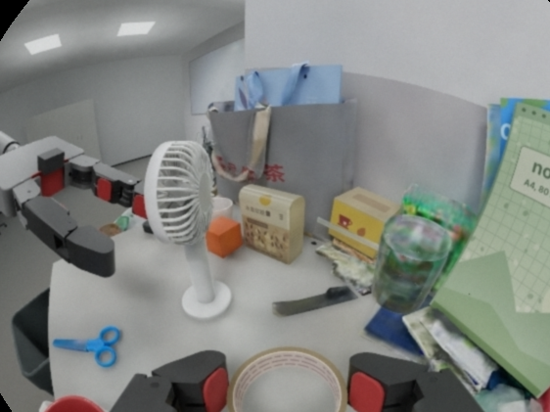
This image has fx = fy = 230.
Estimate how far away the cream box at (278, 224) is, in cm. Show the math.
Actual size ~ 10.4 cm
Opposite edges: (242, 222), (304, 226)
Size in pixels = sqrt((304 - 242)**2 + (226 - 222)**2) = 62 px
Distance from the camera = focal length * actual size / size in pixels = 230 * 10.4 / 62 = 38.6 cm
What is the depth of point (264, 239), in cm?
37.9
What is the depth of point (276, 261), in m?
0.382
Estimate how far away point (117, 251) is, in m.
0.385
